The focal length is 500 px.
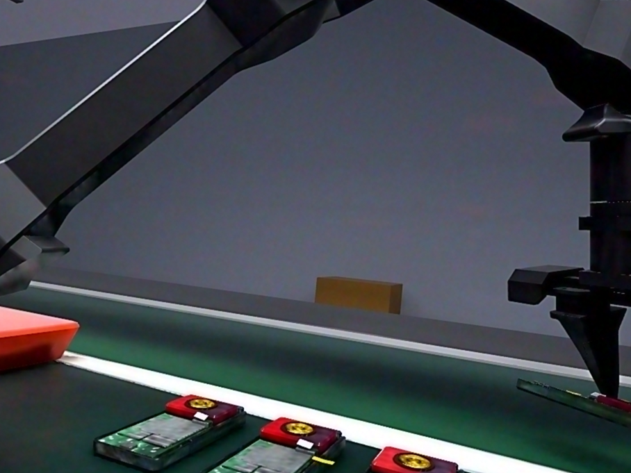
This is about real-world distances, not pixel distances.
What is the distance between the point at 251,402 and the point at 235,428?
0.075 metres

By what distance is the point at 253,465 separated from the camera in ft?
0.997

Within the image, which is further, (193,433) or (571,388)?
(571,388)

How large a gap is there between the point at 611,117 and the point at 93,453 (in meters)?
0.415

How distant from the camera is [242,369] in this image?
0.596 metres

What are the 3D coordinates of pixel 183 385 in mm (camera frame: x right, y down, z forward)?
(-131, 148, 492)

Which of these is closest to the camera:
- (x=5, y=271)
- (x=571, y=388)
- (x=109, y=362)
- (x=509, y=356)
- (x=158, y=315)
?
(x=5, y=271)

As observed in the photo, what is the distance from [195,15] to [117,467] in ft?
0.912

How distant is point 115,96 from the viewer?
286 millimetres

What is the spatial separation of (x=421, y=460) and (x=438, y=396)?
25.0cm

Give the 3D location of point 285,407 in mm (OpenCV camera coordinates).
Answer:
(-27, 156, 454)

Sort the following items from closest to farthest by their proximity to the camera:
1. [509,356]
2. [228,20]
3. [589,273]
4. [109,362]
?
[228,20], [589,273], [109,362], [509,356]

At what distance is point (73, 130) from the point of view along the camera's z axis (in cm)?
28.1

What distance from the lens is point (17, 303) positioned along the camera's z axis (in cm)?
91.9

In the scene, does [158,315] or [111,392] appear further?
[158,315]

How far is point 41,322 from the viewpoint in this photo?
1.691 ft

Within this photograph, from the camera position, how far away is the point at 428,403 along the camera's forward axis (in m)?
0.528

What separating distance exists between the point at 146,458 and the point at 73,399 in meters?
0.157

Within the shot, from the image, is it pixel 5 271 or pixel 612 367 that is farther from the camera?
pixel 612 367

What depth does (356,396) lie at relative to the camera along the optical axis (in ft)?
1.732

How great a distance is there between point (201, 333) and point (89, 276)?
90.4cm

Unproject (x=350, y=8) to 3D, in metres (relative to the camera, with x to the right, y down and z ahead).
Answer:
(0.025, -0.164, 0.369)

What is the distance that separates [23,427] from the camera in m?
0.353
